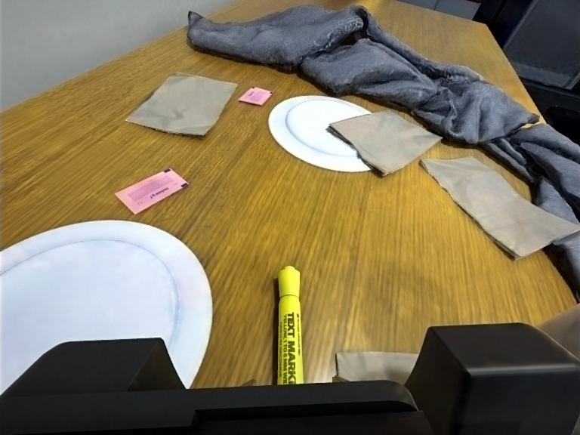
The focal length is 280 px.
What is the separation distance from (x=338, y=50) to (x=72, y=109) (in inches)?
17.51

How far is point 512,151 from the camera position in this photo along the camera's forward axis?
410 millimetres

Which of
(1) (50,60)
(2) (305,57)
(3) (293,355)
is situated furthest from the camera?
(2) (305,57)

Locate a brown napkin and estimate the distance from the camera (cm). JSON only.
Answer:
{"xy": [387, 148], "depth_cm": 38.5}

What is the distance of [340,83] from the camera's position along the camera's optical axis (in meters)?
0.45

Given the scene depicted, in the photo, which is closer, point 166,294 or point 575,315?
point 575,315

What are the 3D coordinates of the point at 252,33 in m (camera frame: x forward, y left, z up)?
(0.529, 0.071, 0.351)

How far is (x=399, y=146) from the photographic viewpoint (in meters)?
0.40

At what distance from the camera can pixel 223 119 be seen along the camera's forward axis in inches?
15.10

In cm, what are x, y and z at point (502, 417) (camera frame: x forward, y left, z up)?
(4.3, -3.3, -3.1)

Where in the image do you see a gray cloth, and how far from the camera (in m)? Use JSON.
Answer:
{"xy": [380, 57], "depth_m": 0.459}

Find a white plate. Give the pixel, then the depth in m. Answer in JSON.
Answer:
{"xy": [304, 120], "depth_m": 0.392}

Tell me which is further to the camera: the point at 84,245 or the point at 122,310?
the point at 84,245

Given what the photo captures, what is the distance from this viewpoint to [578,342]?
0.317 ft

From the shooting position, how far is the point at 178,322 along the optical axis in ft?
0.67

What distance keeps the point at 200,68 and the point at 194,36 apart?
8.7 centimetres

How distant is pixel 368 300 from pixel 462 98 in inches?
15.76

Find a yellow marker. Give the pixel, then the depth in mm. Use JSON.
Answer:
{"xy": [291, 359], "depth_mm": 186}

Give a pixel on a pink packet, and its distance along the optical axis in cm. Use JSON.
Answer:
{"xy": [154, 186], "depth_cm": 28.3}

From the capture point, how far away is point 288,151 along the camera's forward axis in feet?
1.17

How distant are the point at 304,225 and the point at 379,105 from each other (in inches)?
12.44

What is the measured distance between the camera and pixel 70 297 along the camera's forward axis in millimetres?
196
